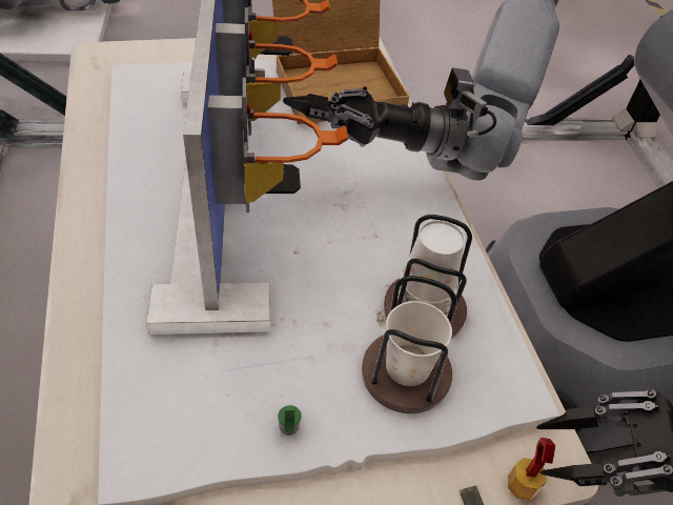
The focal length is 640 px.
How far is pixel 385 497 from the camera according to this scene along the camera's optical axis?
2.246 ft

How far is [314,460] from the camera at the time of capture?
2.255 feet

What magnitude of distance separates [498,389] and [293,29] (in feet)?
2.377

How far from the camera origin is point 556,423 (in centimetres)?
64.9

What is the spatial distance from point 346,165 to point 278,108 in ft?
0.597

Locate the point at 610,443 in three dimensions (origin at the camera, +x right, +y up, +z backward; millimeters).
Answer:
(569, -397, -1317)

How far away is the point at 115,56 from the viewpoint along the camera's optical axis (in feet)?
3.967

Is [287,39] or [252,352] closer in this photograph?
[252,352]

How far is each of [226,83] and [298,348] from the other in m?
0.345

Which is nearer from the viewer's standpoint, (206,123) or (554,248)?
(206,123)

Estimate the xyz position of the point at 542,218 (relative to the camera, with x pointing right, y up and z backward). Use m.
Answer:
(0.473, 0.079, -1.463)

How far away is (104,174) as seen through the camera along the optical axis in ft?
3.256

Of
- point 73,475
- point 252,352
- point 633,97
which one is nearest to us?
point 73,475

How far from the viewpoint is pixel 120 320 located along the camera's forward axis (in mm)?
792

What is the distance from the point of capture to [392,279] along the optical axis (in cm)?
86.3

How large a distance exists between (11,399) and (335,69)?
97.4cm

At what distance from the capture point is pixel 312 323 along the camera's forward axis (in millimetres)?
806
